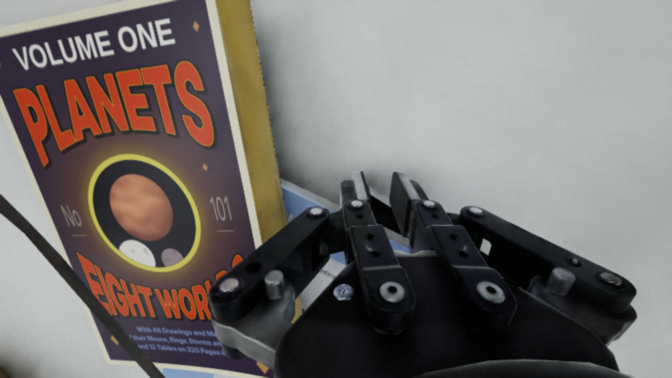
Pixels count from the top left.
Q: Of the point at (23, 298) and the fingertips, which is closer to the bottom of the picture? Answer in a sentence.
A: The point at (23, 298) is closer to the bottom edge than the fingertips.
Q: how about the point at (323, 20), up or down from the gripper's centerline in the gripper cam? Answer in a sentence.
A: In the camera picture, the jaws need to travel toward the point at (323, 20) by going up.
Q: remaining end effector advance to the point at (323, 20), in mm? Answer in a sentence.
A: The forward distance from the fingertips along the gripper's pointing direction to the point at (323, 20) is 18mm.
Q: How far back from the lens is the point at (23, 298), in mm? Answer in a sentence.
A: The distance between the camera and the point at (23, 298) comes out to 219mm.
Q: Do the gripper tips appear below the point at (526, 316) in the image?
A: No.
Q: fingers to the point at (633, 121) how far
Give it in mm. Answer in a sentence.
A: Right now, the point at (633, 121) is 154mm from the gripper tips.
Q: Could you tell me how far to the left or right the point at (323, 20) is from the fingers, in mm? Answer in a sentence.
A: The left/right displacement of the point at (323, 20) relative to the tool tip is 30mm to the left.
